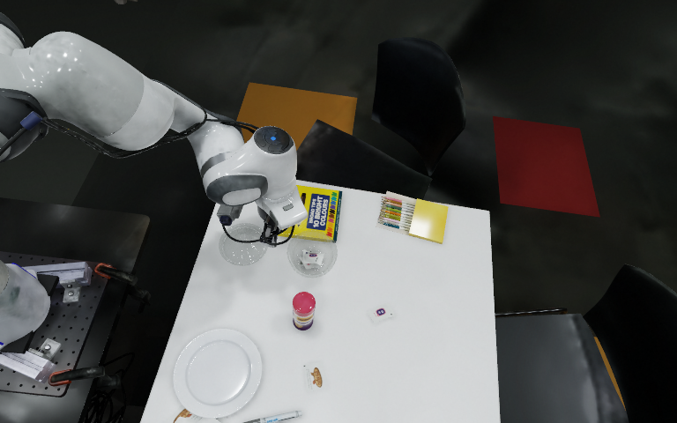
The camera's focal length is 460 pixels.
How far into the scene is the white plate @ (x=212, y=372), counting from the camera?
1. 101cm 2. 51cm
1
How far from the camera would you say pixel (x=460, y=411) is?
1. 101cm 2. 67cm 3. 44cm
1
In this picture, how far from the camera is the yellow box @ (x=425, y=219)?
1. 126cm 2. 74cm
1
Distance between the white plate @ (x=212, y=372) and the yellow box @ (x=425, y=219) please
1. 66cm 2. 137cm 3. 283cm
1
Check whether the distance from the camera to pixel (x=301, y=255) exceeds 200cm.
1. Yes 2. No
2
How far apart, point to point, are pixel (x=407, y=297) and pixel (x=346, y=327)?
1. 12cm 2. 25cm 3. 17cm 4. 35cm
3
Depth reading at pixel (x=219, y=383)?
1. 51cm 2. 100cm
2
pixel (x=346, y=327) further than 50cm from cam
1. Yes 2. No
1
